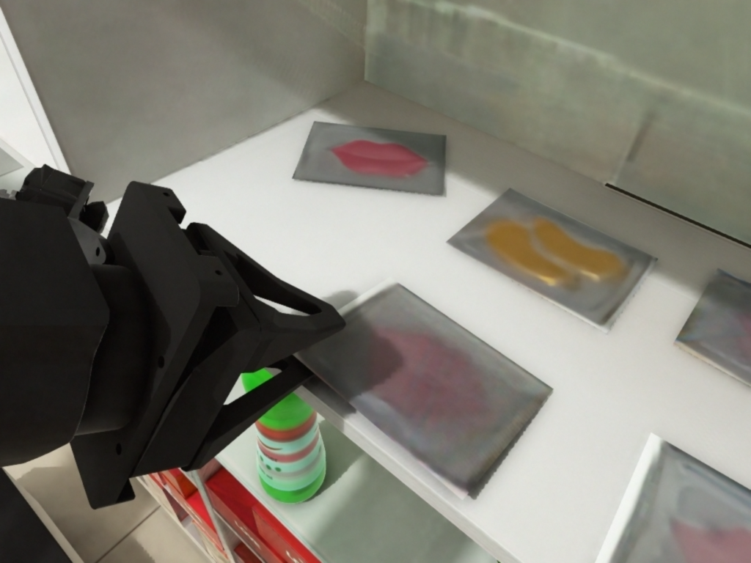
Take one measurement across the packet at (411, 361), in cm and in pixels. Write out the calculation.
Actual span ≈ 10.9 cm
Edge pixels: (345, 305), (508, 444)
Span in the image = √((508 - 345)² + (444 - 305)²) = 214 px
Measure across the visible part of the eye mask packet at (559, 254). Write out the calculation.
Actual span ≈ 10.9 cm
Edge pixels: (481, 211), (632, 296)
Span in the image = √((632 - 481)² + (296 - 211)²) = 173 px
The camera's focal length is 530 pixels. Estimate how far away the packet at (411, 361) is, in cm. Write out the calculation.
Depth = focal length · actual span / span in the image = 530 · 10.9 / 214 = 27.0 cm
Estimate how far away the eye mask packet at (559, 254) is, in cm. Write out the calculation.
Depth = focal length · actual span / span in the image = 530 · 10.9 / 173 = 33.4 cm
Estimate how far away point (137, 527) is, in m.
1.229
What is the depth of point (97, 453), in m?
0.188
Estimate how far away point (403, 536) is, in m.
0.461
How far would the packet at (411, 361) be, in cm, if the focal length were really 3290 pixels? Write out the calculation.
Depth = focal length · actual span / span in the image = 3290 · 10.9 / 214 = 167.6 cm
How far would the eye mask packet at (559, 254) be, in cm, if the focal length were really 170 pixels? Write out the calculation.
Depth = focal length · actual span / span in the image = 170 · 10.9 / 173 = 10.7 cm
